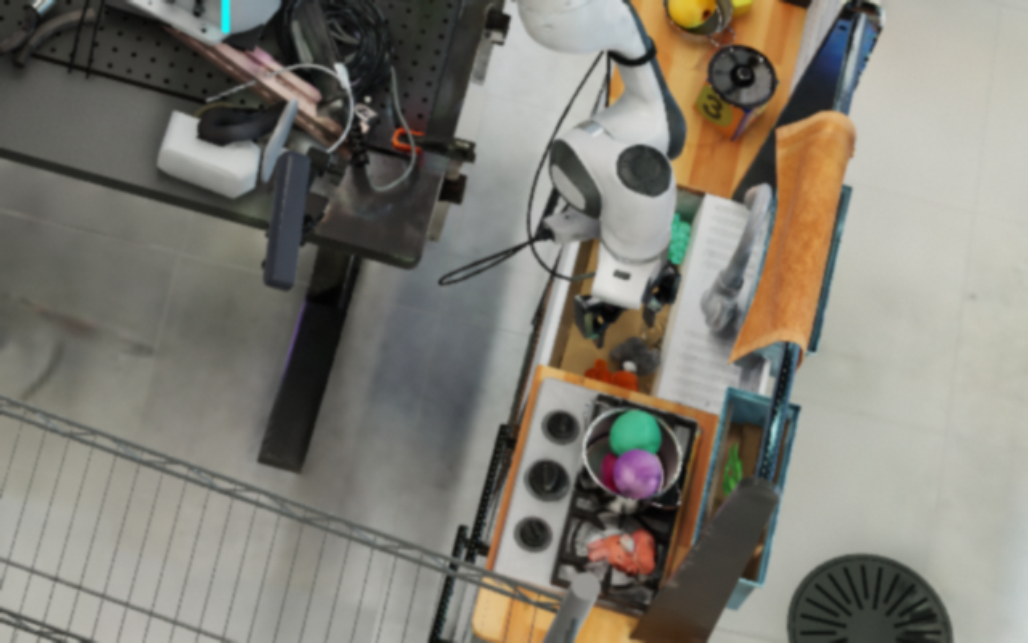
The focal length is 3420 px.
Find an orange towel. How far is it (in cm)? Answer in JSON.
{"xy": [805, 196], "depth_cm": 412.9}
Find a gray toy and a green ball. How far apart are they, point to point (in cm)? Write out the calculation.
Gray toy: pixel (630, 360), depth: about 464.6 cm
Green ball: pixel (641, 438), depth: about 437.3 cm
Offset in the image plane: about 9.5 cm
Depth offset = 464.6 - 437.3 = 27.3 cm
Total distance = sqrt(offset in the image plane^2 + depth offset^2) = sqrt(9.5^2 + 27.3^2) = 28.9 cm
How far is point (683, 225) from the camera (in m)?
4.736
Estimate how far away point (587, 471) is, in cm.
438.2
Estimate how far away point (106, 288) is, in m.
5.115
